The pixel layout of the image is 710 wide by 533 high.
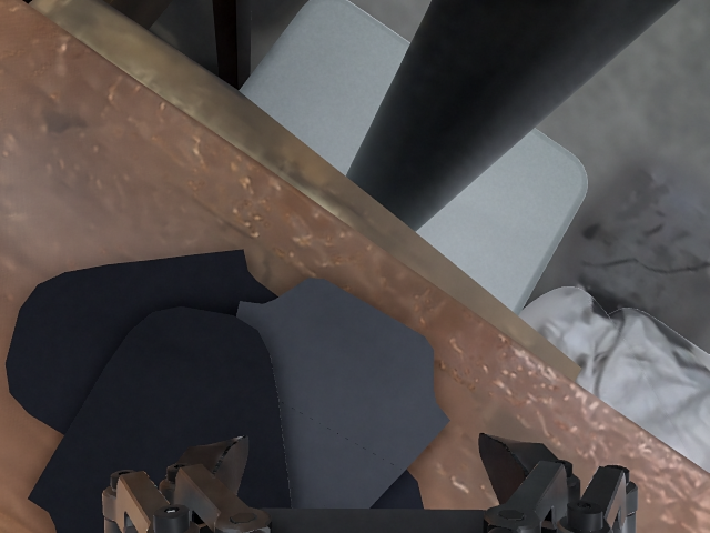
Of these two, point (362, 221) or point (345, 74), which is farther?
point (345, 74)

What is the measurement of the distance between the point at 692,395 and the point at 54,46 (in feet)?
3.81

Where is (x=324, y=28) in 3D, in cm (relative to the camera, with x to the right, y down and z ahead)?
(-4.9, -38.6, 103.5)

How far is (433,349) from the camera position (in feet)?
1.02

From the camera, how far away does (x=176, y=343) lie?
0.938 ft

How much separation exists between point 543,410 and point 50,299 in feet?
0.78

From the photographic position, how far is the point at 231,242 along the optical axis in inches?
12.06

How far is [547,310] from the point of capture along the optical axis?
3.907 feet

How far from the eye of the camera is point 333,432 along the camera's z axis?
291 mm

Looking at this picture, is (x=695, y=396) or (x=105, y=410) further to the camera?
(x=695, y=396)

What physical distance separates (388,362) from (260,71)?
2.632 ft

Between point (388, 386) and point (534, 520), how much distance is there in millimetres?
181

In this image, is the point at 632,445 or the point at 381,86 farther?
the point at 381,86

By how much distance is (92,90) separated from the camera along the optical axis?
1.010 ft

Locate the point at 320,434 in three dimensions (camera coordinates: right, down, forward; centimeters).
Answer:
(-1.6, 7.6, 29.0)

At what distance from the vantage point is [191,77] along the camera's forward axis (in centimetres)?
41.3

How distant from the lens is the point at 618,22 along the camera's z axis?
34.9cm
